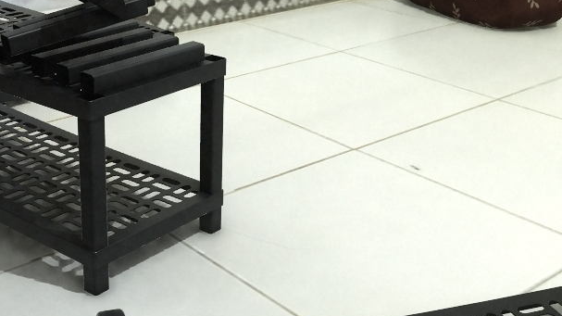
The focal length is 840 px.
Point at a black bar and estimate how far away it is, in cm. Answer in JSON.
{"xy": [10, 39], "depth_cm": 87.3}
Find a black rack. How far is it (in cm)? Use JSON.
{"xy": [89, 253], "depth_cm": 91.4}
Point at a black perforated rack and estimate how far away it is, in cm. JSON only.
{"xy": [448, 313], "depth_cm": 84.7}
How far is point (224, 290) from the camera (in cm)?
94.5
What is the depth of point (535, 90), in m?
1.636
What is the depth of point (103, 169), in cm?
89.3
